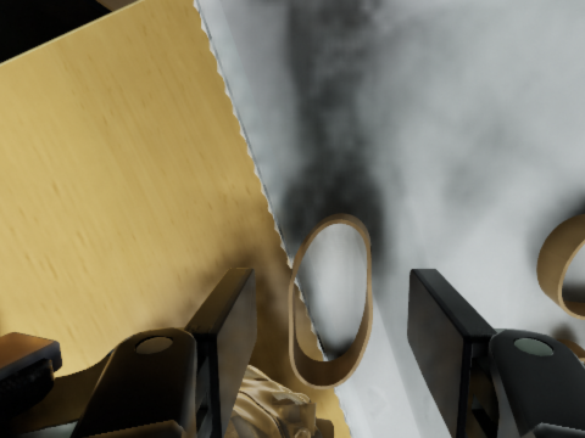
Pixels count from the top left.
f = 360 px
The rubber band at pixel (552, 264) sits 10.8 centimeters from the camera.
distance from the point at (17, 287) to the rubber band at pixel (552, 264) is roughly 35.9 centimeters
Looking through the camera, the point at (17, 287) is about 30.2 centimeters away.
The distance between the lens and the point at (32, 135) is 27.7 centimeters.
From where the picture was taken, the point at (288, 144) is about 10.7 centimeters away.
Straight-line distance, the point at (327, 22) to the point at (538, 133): 7.3 centimeters.
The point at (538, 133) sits 10.7 centimeters from the camera.
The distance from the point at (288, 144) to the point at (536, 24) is 8.2 centimeters.
